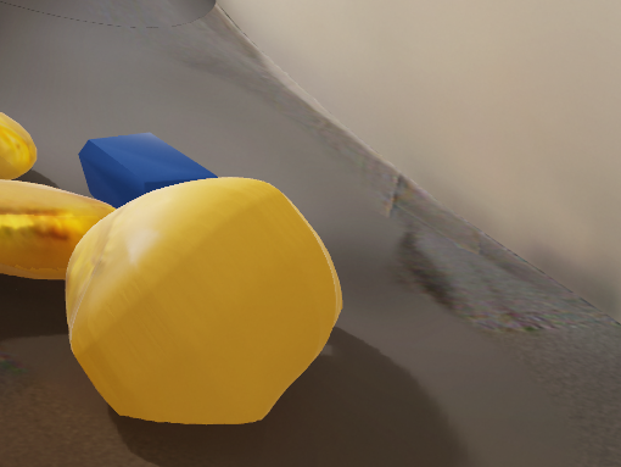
Operator: How far is point x=126, y=334 to point x=155, y=421, in m? Reply in plain English.
Robot: Taking depth into account, point x=126, y=334 and point x=155, y=421 are 0.08 m apart.
Operator: Can you estimate how far point x=261, y=394 is from point x=238, y=418, in m? Reply in plain English.
Robot: The actual distance between point x=238, y=418 and point x=261, y=394 is close to 0.03 m.
Operator: Find the depth of point x=261, y=394. Give it in m. Reply in plain English.
Robot: The z-distance from the camera to point x=261, y=394 is 1.87 m.
Operator: Range to point x=154, y=1, in m? Reply in plain English.
Robot: From where the picture was taken, point x=154, y=1 is about 2.43 m away.
